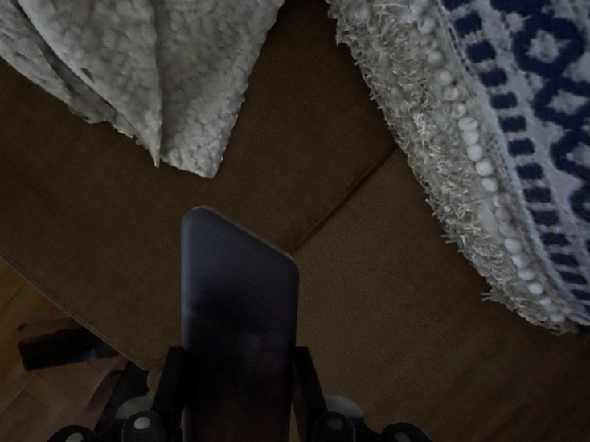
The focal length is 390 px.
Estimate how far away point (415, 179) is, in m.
0.40
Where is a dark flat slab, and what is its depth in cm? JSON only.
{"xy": [223, 276], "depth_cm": 15.9}
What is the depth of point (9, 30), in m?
0.27
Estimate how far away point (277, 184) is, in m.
0.40
